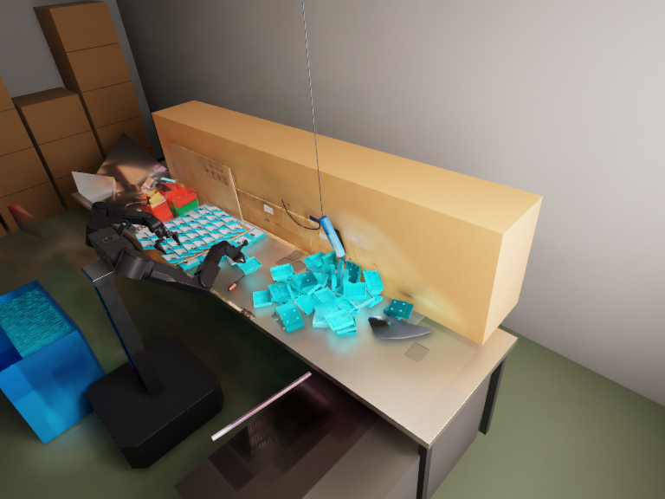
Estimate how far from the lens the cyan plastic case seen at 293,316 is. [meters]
approximately 2.20 metres
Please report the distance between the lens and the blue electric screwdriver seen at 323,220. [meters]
approximately 2.30 metres
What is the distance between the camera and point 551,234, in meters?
approximately 2.54 metres
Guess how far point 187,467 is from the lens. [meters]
approximately 2.41 metres
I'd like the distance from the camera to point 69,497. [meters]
approximately 2.31 metres
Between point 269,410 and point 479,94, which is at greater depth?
point 479,94
